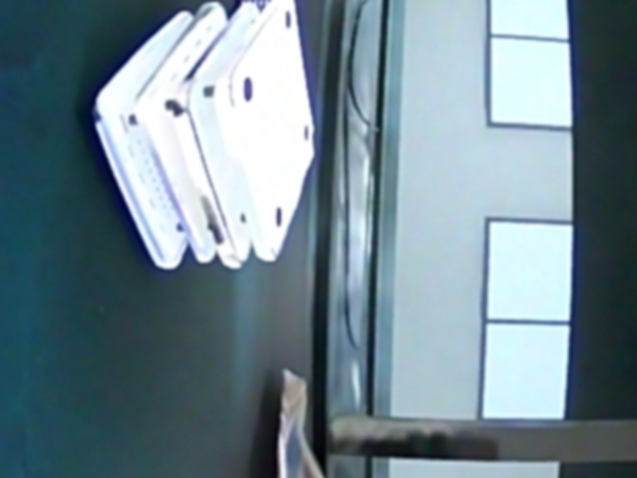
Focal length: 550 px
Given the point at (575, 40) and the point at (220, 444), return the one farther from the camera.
The point at (575, 40) is further.
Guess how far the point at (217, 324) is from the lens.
Around 443 mm.
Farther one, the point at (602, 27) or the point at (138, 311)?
The point at (602, 27) is further.
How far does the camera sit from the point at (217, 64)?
It's roughly 269 mm from the lens.
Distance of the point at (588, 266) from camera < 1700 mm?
yes
